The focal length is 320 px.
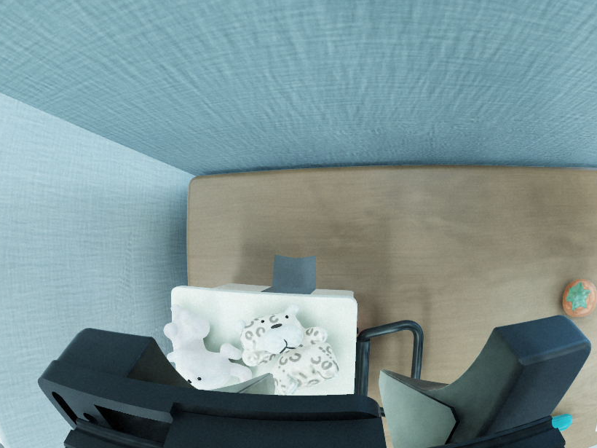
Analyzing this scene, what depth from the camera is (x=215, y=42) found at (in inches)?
4.81

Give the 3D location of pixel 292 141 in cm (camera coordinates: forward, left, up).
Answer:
(26.7, 0.6, 7.1)

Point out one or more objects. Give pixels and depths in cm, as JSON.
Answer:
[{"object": "leopard spotted plush toy", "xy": [304, 371], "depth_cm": 18.7}, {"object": "toy fruit", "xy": [578, 301], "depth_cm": 23.1}]

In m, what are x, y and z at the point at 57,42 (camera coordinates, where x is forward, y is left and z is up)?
(0.098, 0.113, 0.081)

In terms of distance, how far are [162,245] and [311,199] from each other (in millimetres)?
196

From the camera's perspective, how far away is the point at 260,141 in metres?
0.266

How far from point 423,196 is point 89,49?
30.1cm

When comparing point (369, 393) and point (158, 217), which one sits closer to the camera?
point (369, 393)

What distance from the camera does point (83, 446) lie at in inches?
1.34

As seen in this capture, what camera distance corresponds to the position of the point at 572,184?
0.870 feet

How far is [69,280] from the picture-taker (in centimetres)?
24.7

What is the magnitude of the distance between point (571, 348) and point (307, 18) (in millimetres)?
133

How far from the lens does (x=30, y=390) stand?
0.601ft

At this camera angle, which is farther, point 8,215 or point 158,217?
point 158,217

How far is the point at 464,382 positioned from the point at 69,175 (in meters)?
0.338

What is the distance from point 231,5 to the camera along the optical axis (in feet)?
0.322

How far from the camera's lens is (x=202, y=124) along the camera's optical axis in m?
0.221

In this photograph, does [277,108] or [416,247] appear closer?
[277,108]
